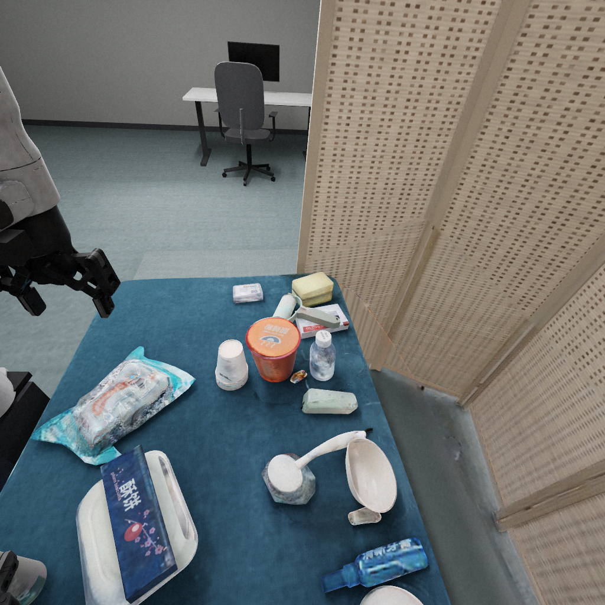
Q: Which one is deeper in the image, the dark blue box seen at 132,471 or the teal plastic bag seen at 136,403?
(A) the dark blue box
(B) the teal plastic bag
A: B
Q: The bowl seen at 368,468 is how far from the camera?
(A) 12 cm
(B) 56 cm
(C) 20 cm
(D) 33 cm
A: B
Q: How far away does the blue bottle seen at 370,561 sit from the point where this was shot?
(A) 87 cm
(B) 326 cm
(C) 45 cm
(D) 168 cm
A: C
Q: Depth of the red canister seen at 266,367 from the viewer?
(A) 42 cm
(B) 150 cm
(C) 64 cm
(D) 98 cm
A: C
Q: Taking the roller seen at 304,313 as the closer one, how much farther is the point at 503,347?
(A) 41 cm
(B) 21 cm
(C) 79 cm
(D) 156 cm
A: A
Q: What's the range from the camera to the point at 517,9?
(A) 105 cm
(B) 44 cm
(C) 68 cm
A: C
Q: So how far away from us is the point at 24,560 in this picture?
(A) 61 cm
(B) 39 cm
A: B
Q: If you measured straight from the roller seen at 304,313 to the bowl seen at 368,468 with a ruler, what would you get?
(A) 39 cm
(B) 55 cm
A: A
